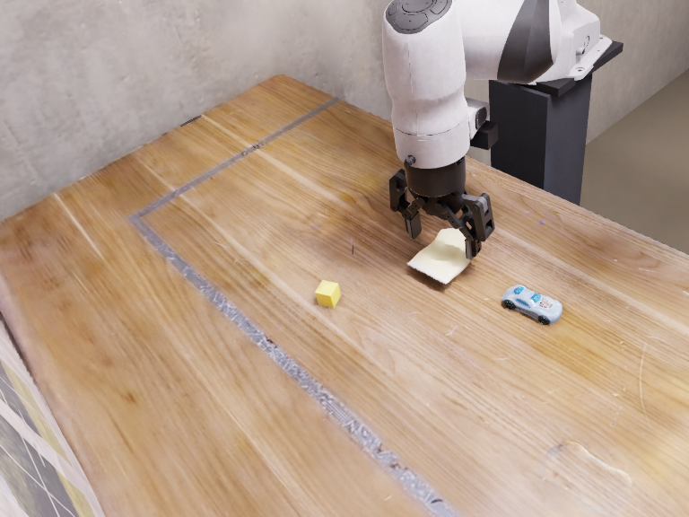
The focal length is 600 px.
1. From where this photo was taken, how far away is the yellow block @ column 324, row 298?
About 32.2 inches.
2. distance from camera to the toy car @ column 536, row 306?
About 29.1 inches.
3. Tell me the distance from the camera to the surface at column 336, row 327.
About 31.5 inches.
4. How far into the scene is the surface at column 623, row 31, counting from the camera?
About 87.1 inches.
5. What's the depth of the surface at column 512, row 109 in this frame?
About 47.1 inches.
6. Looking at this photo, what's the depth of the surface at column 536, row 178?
About 49.3 inches.
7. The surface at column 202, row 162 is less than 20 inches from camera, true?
No.
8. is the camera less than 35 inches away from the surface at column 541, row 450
Yes.
